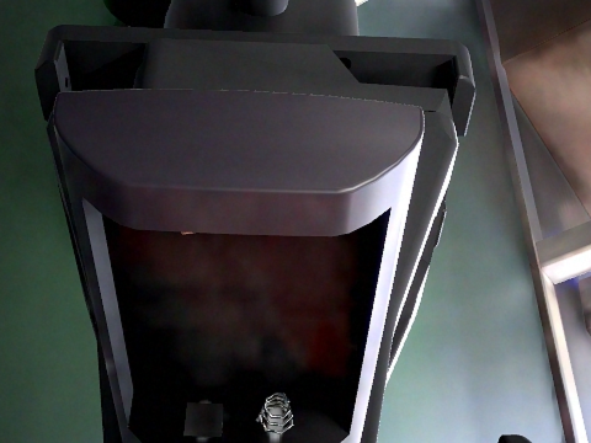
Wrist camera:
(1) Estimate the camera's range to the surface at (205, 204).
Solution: Somewhere near 97 mm.
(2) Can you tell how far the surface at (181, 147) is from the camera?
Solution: It's 99 mm away.
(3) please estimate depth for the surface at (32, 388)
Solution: Approximately 379 mm.
